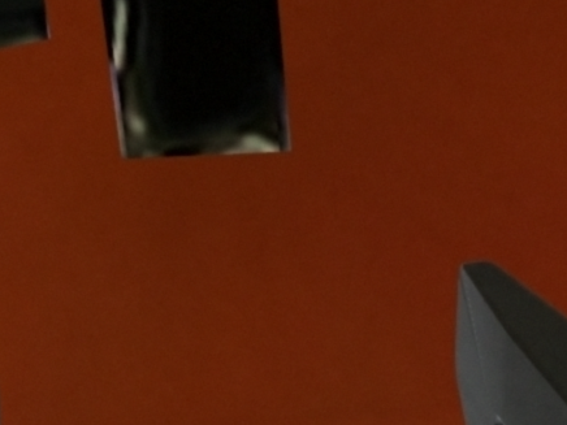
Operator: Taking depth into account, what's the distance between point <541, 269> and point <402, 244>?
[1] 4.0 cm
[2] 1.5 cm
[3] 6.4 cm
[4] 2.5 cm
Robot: 1
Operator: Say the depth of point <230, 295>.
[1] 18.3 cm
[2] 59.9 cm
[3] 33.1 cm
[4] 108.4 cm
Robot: 3
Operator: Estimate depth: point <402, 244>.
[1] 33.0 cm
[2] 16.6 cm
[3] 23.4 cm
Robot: 1
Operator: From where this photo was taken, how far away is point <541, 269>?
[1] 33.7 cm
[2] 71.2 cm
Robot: 1
